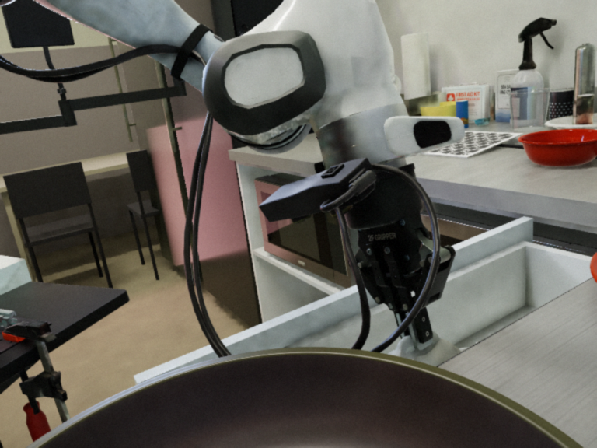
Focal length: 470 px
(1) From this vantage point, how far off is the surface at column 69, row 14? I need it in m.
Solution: Maybe 0.46 m.
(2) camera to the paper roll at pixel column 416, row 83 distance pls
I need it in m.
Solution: Roughly 1.82 m.
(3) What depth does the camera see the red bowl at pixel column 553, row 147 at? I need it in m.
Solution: Around 0.90 m.
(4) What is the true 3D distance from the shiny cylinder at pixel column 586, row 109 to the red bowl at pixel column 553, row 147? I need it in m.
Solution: About 0.46 m, straight-line.
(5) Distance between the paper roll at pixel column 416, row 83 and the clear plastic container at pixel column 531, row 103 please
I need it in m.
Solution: 0.56 m or so.
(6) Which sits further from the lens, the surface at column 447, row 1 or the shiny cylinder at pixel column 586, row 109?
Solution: The surface at column 447, row 1.
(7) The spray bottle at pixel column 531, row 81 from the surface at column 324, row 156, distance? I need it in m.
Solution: Close to 1.26 m.
